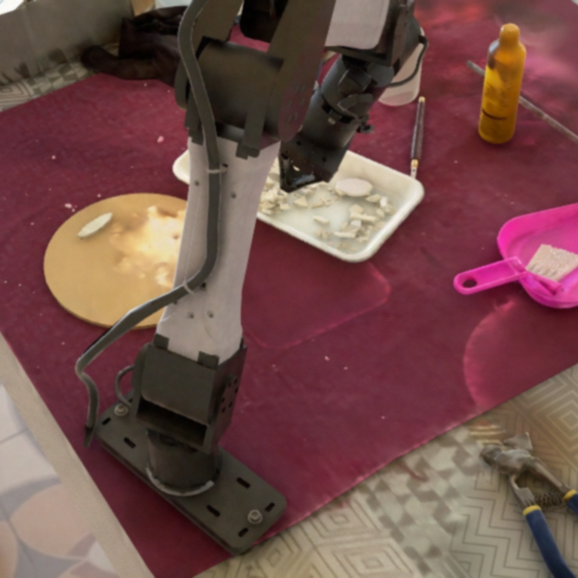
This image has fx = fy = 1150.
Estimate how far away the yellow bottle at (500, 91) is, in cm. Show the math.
True span ≈ 4.1 cm
Edge pixels: (483, 89), (519, 94)
Span in pixels = √((519 - 483)² + (94 - 89)²) = 36 px
Depth = focal length · true span / span in pixels = 1150 · 4.1 / 36 = 131.0 cm
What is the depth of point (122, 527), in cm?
105.8
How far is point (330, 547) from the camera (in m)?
1.036
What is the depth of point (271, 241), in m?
1.297
